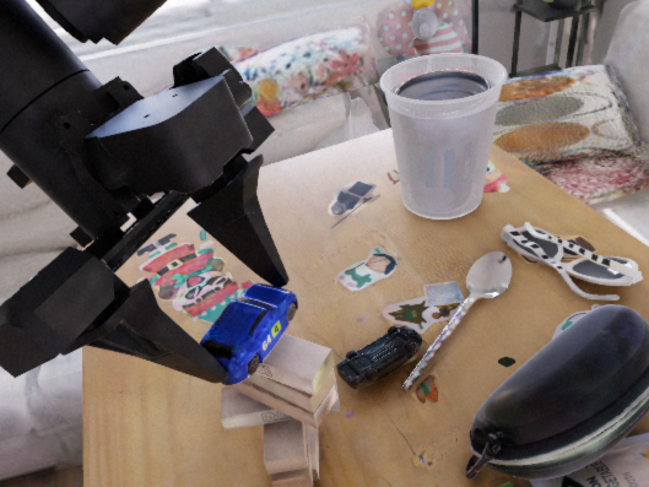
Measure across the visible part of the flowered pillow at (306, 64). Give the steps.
True size ≈ 21.3 cm
Opposite edges: (297, 36), (317, 99)
Size in pixels = √((317 − 297)² + (99 − 36)²) = 66 px
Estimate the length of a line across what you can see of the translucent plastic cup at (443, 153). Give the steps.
True size ≈ 16.9 cm
Opposite edges: (443, 54), (443, 219)
Size in pixels = 219 − 54 = 165 px
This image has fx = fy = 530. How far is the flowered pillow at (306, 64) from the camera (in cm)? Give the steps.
Depth = focal length × true size ÷ size in pixels = 530 × 21.3 ÷ 66 = 171.0 cm
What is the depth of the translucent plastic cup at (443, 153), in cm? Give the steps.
Depth = focal length × true size ÷ size in pixels = 530 × 16.9 ÷ 165 = 54.3 cm
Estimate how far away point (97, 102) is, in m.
0.25
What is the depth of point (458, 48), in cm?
182.6
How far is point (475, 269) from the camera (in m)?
0.48
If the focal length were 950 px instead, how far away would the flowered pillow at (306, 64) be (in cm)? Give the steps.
Depth = focal length × true size ÷ size in pixels = 950 × 21.3 ÷ 66 = 306.6 cm
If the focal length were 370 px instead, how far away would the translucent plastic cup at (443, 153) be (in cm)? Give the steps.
Depth = focal length × true size ÷ size in pixels = 370 × 16.9 ÷ 165 = 37.9 cm
